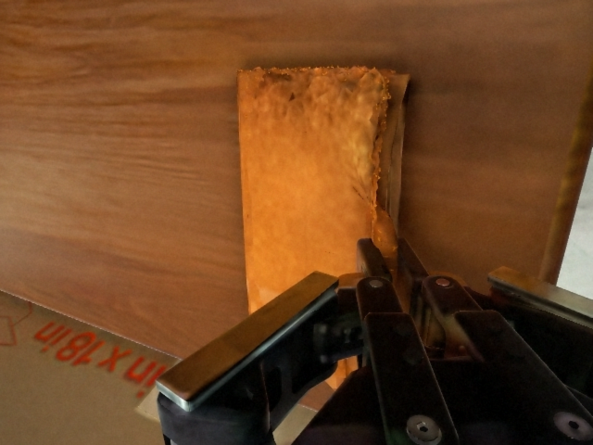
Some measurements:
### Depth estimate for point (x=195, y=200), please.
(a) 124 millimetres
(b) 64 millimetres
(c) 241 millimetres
c

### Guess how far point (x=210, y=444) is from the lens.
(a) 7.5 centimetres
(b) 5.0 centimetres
a

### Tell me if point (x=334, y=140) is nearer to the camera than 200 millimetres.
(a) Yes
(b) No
a

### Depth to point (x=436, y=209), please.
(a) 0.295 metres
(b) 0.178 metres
b

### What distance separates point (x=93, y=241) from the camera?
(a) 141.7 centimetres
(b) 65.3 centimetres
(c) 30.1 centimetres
c

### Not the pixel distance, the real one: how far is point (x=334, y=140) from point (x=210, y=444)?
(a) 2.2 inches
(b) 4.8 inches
b

